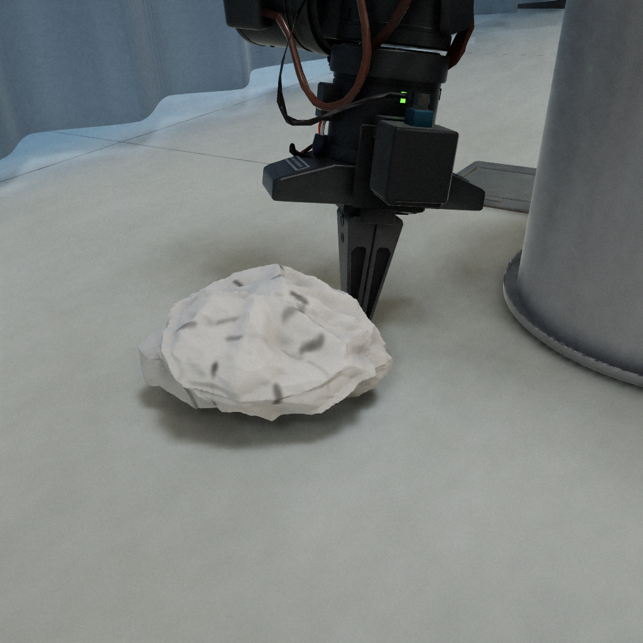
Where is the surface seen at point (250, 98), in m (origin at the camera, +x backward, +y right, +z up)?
(-1.087, -0.118, 0.368)

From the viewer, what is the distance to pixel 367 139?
0.327 m

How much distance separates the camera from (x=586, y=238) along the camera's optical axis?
1.185 feet

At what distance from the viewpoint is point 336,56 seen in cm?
33.1

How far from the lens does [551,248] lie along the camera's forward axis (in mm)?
390

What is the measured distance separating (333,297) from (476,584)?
151 millimetres

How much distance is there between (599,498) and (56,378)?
30.7 cm

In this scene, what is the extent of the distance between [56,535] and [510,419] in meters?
0.225

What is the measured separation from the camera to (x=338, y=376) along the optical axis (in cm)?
31.4

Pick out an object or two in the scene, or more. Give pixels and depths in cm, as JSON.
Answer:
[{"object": "grey square panel", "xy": [491, 166], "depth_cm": 69.5}]

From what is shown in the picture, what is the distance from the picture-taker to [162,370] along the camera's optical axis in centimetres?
34.5

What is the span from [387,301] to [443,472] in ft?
0.562

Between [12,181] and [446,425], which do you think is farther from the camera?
[12,181]

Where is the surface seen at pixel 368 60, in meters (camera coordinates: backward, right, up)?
(-0.313, 0.023, 0.124)

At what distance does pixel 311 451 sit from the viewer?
329 millimetres

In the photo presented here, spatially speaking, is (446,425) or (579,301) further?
(579,301)

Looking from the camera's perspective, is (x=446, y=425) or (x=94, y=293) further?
(x=94, y=293)

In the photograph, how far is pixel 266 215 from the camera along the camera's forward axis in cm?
61.8
